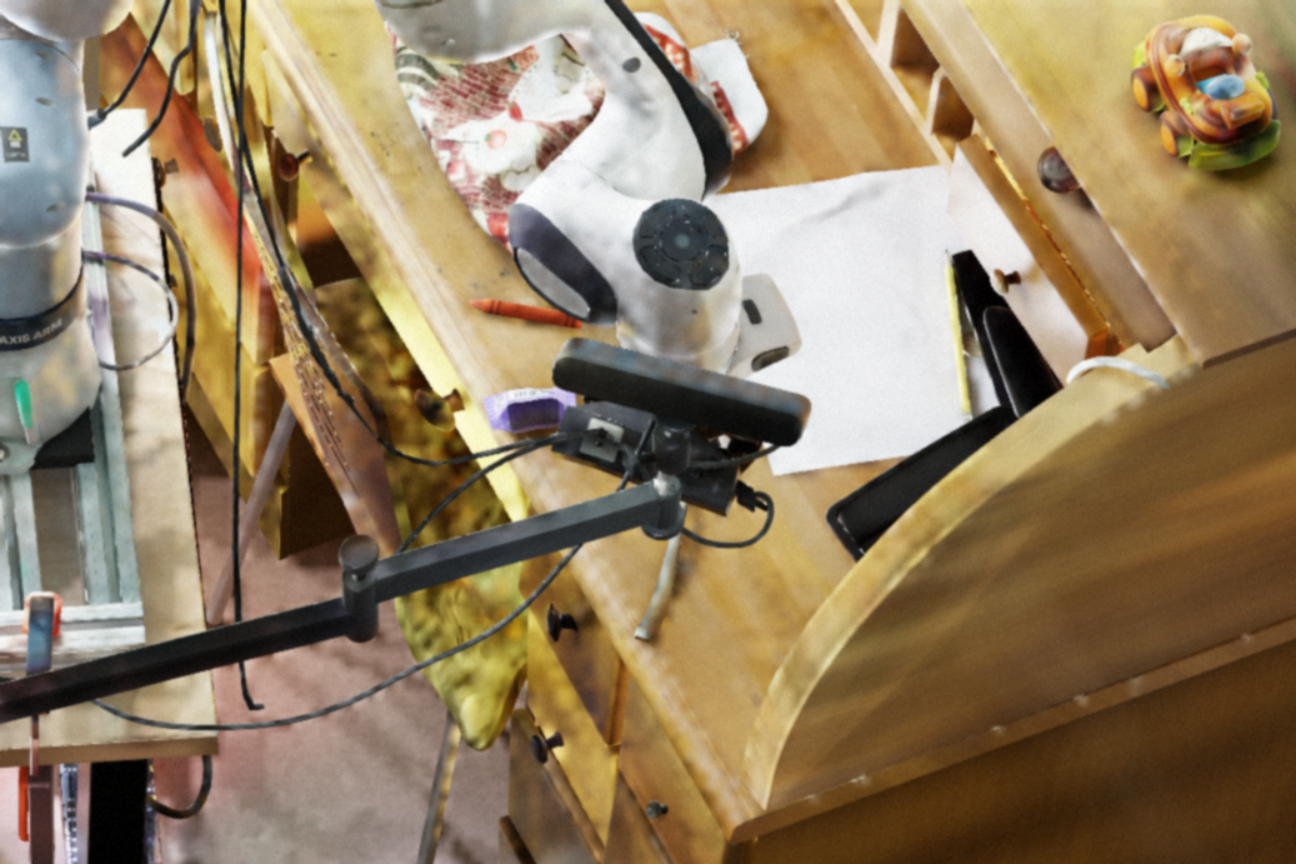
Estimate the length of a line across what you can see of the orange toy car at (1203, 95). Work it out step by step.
True size ≈ 11.5 cm
Edges: (1172, 21), (1234, 167)
Size in pixels = √((1234 - 1172)² + (167 - 21)²) = 159 px
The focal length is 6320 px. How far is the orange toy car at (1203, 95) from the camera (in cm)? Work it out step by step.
Depth = focal length × true size / size in pixels = 6320 × 11.5 / 159 = 457.1 cm
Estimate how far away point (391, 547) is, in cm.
510.1
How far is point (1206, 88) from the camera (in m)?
4.51
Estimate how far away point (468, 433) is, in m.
5.02
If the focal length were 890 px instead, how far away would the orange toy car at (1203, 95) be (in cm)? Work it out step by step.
Depth = focal length × true size / size in pixels = 890 × 11.5 / 159 = 64.4 cm
